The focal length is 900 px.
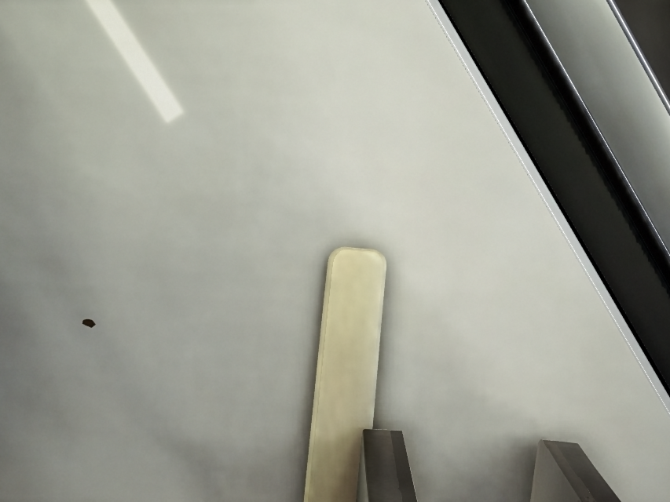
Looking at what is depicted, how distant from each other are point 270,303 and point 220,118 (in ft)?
0.11

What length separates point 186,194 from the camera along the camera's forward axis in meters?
0.16

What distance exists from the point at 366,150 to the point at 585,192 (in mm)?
83

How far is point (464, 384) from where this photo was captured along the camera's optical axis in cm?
16.8

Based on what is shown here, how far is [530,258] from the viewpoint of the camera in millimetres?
164

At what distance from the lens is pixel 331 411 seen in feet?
0.53

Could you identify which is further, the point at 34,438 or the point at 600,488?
the point at 34,438

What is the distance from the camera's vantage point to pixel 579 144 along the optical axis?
21.8cm

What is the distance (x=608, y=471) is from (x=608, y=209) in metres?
0.07

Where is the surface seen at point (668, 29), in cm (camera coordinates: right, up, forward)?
(36.8, 24.5, 100.1)

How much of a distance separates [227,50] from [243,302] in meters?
0.04

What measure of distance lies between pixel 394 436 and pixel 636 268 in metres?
0.10

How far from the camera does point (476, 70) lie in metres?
0.16

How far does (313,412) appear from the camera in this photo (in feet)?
0.54

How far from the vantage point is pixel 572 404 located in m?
0.17

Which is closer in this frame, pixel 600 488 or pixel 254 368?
pixel 600 488

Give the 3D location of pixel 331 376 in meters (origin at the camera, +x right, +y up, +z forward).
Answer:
(-0.001, -0.023, 0.161)

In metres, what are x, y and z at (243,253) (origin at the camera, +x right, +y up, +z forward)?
(-0.016, -0.001, 0.162)

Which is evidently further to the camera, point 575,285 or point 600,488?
point 575,285

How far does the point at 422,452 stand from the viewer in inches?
6.72
